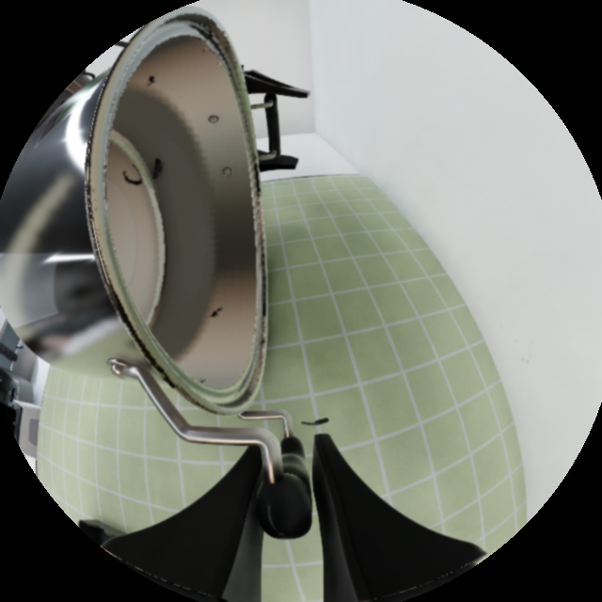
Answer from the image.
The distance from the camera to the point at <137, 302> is 0.17 metres.
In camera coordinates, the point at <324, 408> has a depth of 0.15 metres.
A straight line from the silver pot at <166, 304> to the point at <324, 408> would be 0.19 metres long.
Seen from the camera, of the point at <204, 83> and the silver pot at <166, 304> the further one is the silver pot at <166, 304>.
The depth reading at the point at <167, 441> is 0.13 metres.
